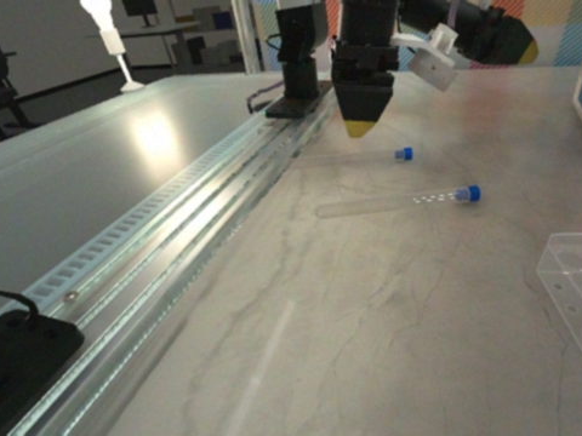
Prompt: What's the distance from my viewpoint to the spot at pixel <292, 41>?
Response: approximately 0.519 m

Prompt: What is the range offset of the spot at pixel <215, 218> behind the spot at pixel <79, 336>?
Response: approximately 0.138 m

Prompt: Of the clear test tube rack seen at <566, 260> and the spot at pixel <488, 430>, which sits deeper in the scene?
Response: the clear test tube rack seen at <566, 260>

Prompt: Tell me how far into the scene the spot at pixel <5, 344> sits, measured from the camera.
Response: approximately 0.226 m

Prompt: Estimate how far from the lens the spot at pixel <277, 383> is.
Response: approximately 0.195 m

Prompt: What's the distance from my viewpoint to the spot at pixel <501, 405>?
Response: approximately 0.161 m

